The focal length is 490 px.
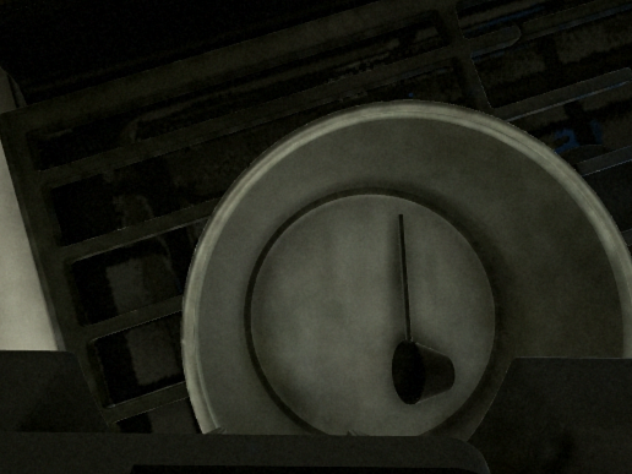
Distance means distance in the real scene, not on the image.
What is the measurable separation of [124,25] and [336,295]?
22.2 cm

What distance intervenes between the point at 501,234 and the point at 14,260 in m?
0.312

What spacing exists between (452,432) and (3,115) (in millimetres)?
332

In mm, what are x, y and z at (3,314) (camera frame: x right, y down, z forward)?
(-209, 52, 319)

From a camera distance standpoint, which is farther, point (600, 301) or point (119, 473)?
point (600, 301)

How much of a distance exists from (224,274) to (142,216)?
132 millimetres

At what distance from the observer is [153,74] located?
1.017 ft

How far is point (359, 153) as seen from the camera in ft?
0.828

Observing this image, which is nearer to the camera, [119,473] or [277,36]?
[119,473]

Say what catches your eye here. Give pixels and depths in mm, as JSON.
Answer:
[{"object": "dark coffee scoop", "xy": [420, 370], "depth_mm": 295}]

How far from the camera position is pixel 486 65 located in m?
0.402

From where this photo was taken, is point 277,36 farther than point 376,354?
Yes

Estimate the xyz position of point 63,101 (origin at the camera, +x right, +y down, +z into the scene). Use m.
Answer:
(-0.159, -0.086, 0.303)

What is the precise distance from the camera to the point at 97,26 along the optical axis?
0.308 m

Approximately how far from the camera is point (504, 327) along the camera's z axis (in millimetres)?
299

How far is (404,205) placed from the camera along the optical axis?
30.7 cm

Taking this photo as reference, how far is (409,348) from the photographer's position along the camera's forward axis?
29.0 centimetres

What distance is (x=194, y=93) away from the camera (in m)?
0.351
